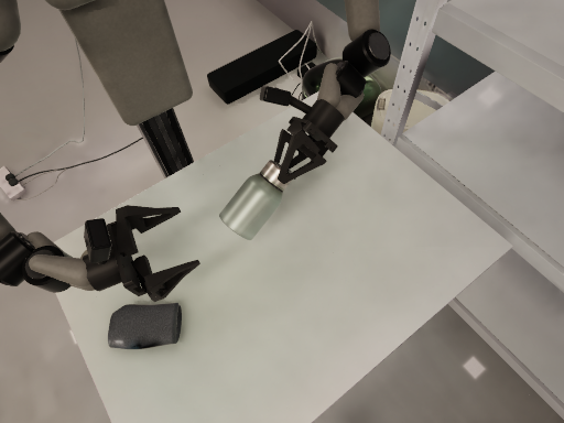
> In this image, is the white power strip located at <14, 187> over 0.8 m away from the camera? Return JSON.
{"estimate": true}
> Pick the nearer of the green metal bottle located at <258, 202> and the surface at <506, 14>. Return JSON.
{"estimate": "green metal bottle located at <258, 202>"}
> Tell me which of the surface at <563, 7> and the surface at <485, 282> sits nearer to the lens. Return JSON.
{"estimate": "surface at <563, 7>"}
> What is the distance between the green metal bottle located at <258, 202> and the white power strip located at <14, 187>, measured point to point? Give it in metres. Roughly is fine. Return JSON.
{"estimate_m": 1.76}
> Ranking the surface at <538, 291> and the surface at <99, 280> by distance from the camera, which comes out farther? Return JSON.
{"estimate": "surface at <538, 291>"}
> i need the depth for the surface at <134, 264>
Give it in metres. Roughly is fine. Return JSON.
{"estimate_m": 0.57}
